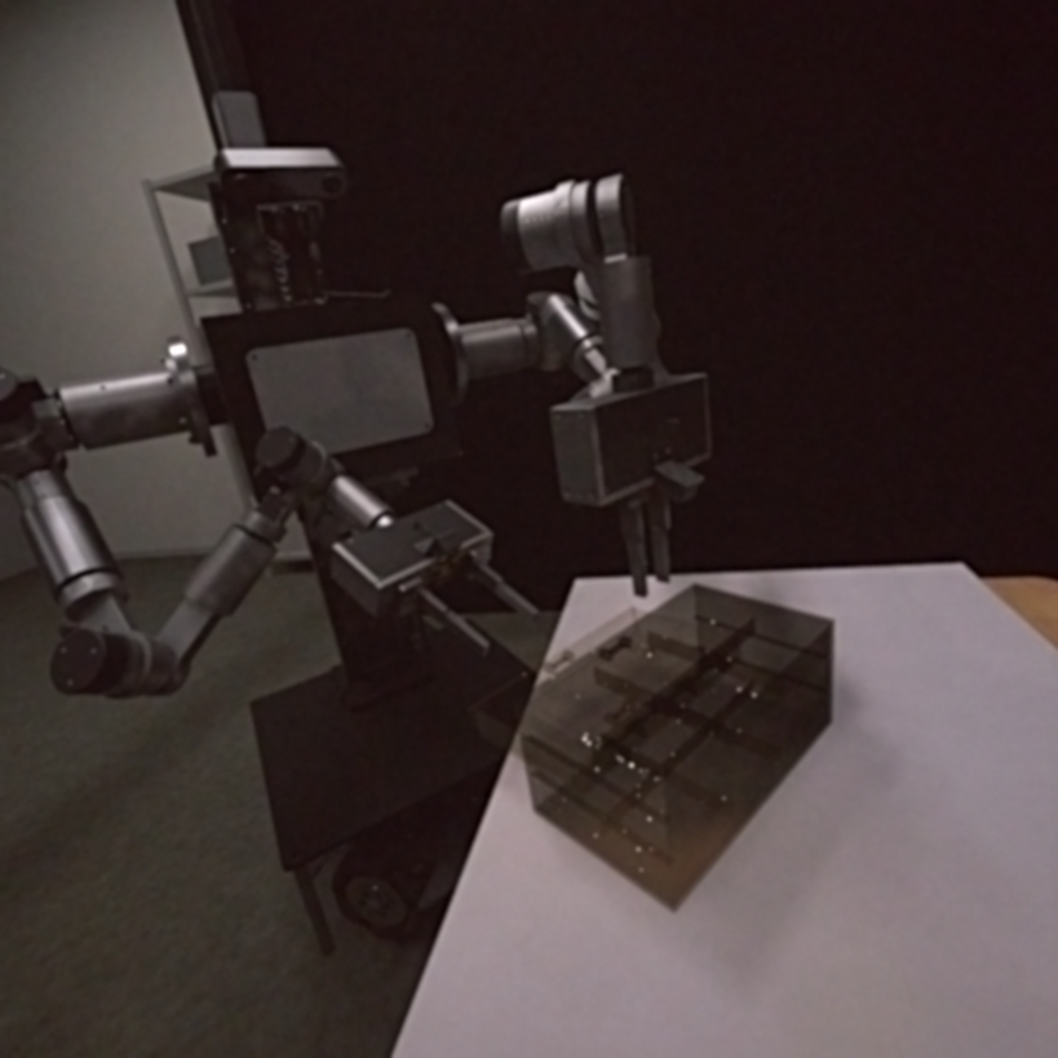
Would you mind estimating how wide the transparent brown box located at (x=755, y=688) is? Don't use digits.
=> Two hundred fifty-two millimetres
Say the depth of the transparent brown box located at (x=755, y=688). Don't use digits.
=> Four hundred three millimetres
